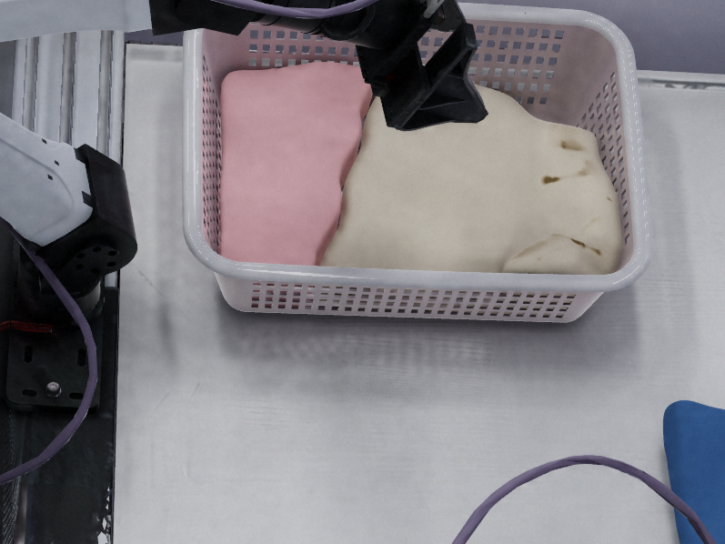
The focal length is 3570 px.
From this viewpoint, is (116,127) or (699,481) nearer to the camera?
(699,481)

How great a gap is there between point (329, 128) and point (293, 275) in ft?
0.620

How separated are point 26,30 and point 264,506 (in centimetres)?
45.0

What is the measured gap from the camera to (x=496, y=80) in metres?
2.871

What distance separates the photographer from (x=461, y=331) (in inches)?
109.39

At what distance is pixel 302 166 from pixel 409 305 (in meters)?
0.141

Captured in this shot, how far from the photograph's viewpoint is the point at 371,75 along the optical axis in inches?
98.90

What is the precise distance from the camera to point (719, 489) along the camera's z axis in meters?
2.670

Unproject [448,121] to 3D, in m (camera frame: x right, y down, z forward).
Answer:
(0.062, -0.108, 2.552)

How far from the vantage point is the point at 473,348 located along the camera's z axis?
2.770 meters

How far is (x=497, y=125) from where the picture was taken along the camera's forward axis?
2.836 meters

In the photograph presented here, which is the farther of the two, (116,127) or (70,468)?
(116,127)

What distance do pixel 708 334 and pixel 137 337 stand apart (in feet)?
1.472

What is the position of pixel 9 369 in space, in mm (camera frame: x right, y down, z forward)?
(-266, 74, 2692)

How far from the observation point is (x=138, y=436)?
269.2 cm

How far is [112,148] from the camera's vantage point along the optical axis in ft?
9.310

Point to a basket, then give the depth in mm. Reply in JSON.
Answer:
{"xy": [216, 51], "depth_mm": 2823}
